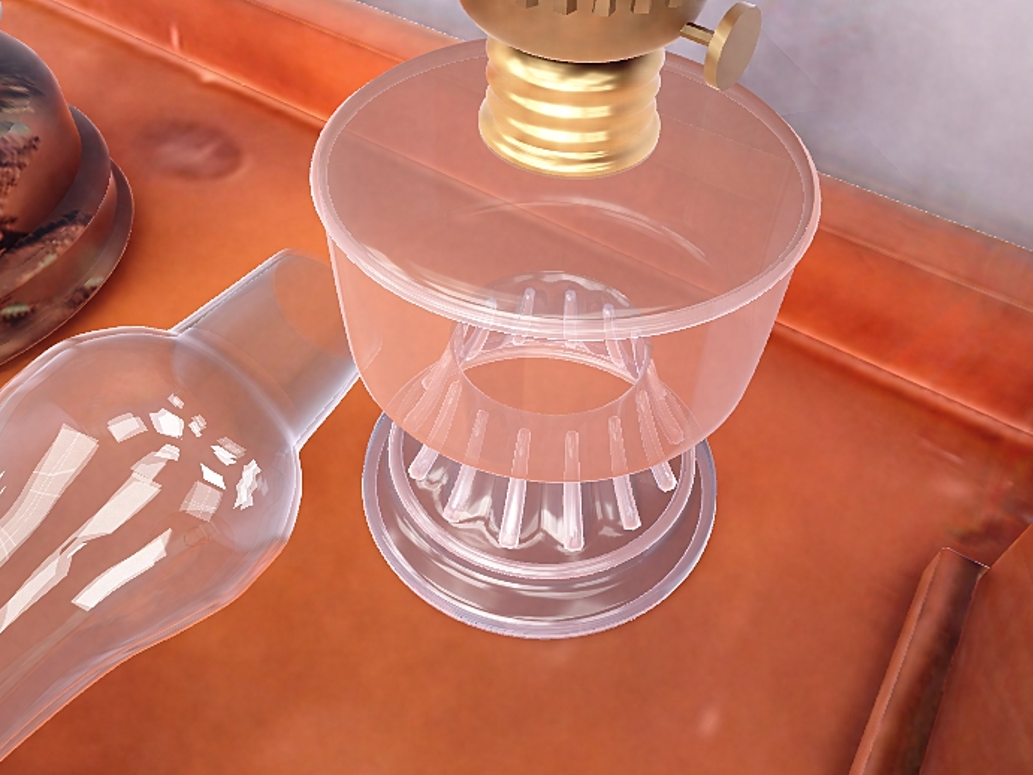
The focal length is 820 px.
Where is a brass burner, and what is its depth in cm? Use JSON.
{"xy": [592, 114], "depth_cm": 9.5}
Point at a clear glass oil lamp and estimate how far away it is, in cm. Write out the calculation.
Location: (574, 476)
Opposite edges: (330, 255), (741, 398)
Size in pixels = √((741 − 330)² + (398 − 255)²) = 435 px
True size ≈ 5.8 cm
Depth = focal length × true size ÷ size in pixels = 820 × 5.8 ÷ 435 = 10.9 cm
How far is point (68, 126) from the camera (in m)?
0.192
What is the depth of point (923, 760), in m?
0.125
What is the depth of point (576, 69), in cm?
9.1
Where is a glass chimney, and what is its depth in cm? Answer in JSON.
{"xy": [57, 470], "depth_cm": 11.0}
